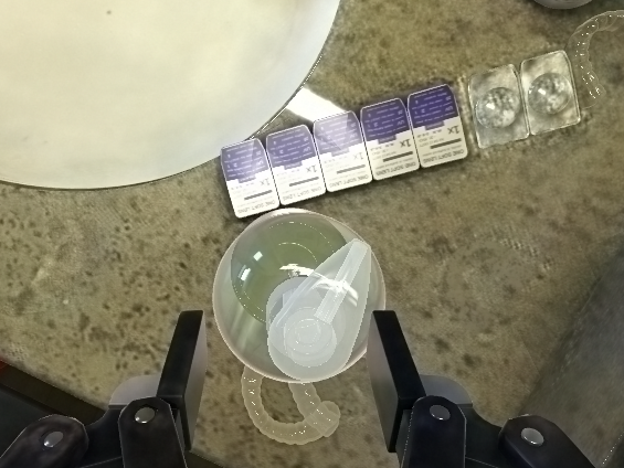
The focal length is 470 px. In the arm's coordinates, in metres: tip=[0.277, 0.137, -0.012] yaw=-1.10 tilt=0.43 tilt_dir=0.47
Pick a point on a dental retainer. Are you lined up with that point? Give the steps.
Dental retainer: at (613, 22)
Going straight down, the gripper lands at: (284, 303)
Error right in the image ~ 0.196 m
Error up in the image ~ 0.147 m
Image right, in the arm's axes = (cos(yaw), sin(yaw)) = (cos(-1.10), sin(-1.10)) = (0.454, -0.891)
Image up, in the arm's axes = (-sin(yaw), cos(yaw)) = (0.891, 0.454)
Move = error right * image right + error up * image up = 0.196 * (0.454, -0.891) + 0.147 * (0.891, 0.454) = (0.220, -0.108) m
New position = tip + move = (0.277, 0.137) + (0.220, -0.108) = (0.497, 0.029) m
Length of the move = sqrt(0.220**2 + (-0.108)**2) = 0.245 m
Lined up (within 0.02 m)? 0.245 >= 0.02, so no
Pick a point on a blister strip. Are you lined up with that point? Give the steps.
Blister strip: at (344, 140)
Going straight down, the gripper lands at: (284, 303)
Error right in the image ~ 0.038 m
Error up in the image ~ 0.079 m
Image right, in the arm's axes = (cos(yaw), sin(yaw)) = (cos(-1.10), sin(-1.10)) = (0.454, -0.891)
Image up, in the arm's axes = (-sin(yaw), cos(yaw)) = (0.891, 0.454)
Move = error right * image right + error up * image up = 0.038 * (0.454, -0.891) + 0.079 * (0.891, 0.454) = (0.088, 0.002) m
New position = tip + move = (0.277, 0.137) + (0.088, 0.002) = (0.365, 0.139) m
Length of the move = sqrt(0.088**2 + 0.002**2) = 0.088 m
Lined up (within 0.02 m)? 0.088 >= 0.02, so no
